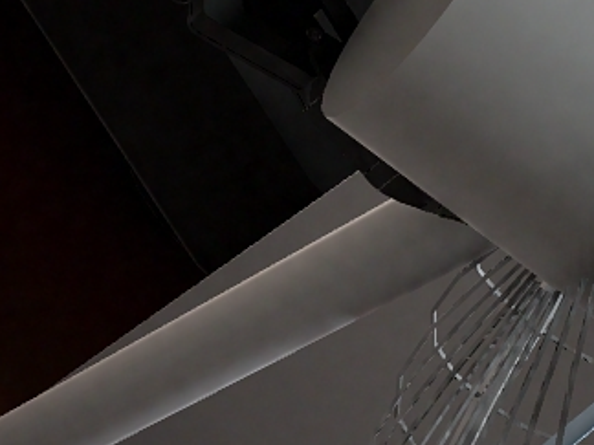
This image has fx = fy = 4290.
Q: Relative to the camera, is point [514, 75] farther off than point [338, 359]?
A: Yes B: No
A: B: No
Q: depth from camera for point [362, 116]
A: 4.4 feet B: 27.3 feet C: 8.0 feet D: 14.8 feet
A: A: 4.4 feet
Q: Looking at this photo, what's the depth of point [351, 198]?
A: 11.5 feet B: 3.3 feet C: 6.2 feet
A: C: 6.2 feet
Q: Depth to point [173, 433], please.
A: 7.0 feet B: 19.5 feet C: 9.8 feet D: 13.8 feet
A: A: 7.0 feet
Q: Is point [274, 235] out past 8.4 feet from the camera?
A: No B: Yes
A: A: No
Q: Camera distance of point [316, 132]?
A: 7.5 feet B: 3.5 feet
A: A: 7.5 feet
